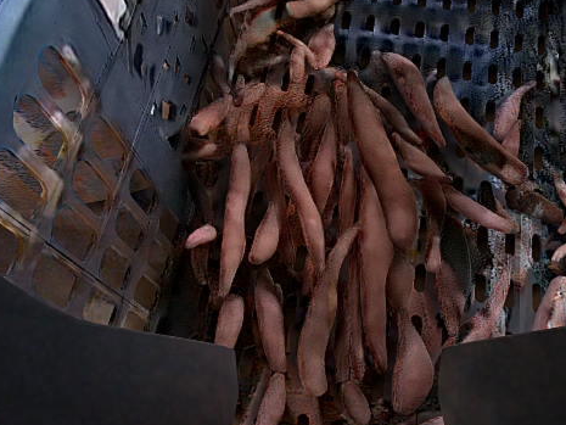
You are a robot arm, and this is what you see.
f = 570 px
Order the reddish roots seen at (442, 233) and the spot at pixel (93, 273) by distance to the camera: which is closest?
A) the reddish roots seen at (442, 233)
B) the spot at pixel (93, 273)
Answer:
B
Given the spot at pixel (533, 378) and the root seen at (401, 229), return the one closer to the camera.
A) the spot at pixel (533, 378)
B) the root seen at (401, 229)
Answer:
A
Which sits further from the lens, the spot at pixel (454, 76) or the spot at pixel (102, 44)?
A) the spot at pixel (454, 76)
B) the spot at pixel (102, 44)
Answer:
A
